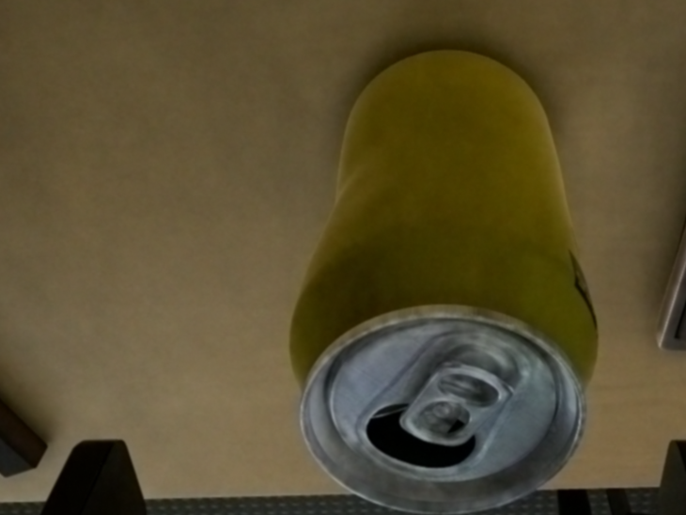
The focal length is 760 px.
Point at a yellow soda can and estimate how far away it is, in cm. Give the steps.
Pixel: (450, 186)
Edge pixels: (295, 306), (581, 261)
Span in the image = √((581 - 295)² + (306 - 261)²) = 290 px
Real span ≈ 5.8 cm
Depth = focal length × real span / span in the image = 760 × 5.8 / 290 = 15.2 cm
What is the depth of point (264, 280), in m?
0.281
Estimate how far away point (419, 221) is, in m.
0.144
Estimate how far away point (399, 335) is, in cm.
13.7
